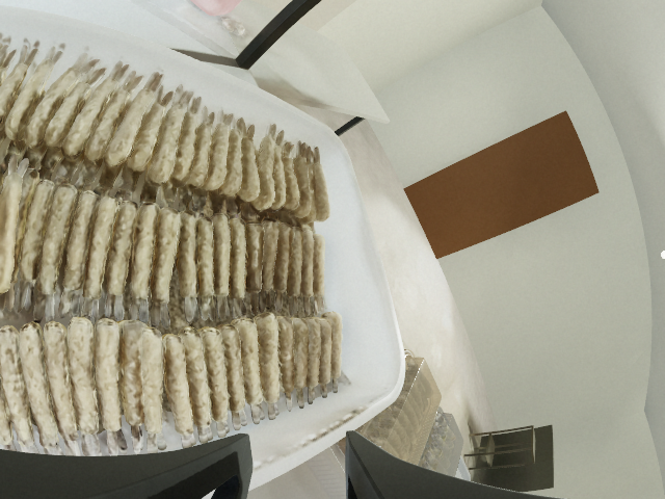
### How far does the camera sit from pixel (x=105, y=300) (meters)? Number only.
0.154

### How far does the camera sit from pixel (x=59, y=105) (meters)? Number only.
0.122

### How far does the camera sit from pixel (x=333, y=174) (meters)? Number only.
0.344

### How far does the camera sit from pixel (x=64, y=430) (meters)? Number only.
0.092

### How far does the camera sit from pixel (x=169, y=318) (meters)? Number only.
0.184

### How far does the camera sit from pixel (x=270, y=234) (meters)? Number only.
0.267

